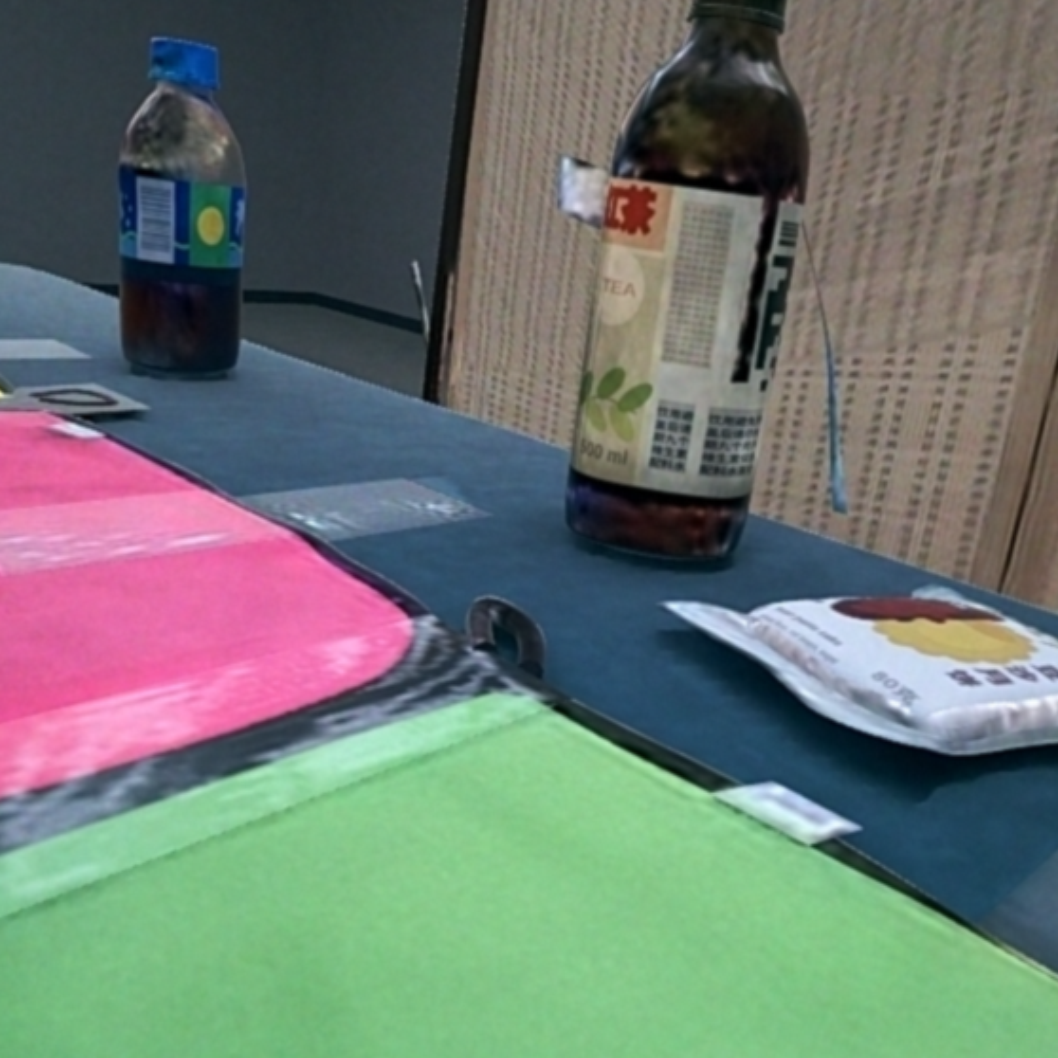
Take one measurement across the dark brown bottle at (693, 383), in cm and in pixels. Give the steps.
Physical size ≈ 15.7 cm
Edge pixels: (663, 64), (710, 559)
Size in pixels = √((710 − 663)² + (559 − 64)²) = 497 px
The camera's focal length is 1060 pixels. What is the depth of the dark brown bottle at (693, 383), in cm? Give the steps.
Distance = focal length × physical size ÷ size in pixels = 1060 × 15.7 ÷ 497 = 33.5 cm
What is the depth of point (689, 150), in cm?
32.3
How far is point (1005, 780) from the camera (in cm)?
24.8
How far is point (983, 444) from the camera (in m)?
0.785
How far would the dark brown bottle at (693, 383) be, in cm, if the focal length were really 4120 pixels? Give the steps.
Distance = focal length × physical size ÷ size in pixels = 4120 × 15.7 ÷ 497 = 130.1 cm
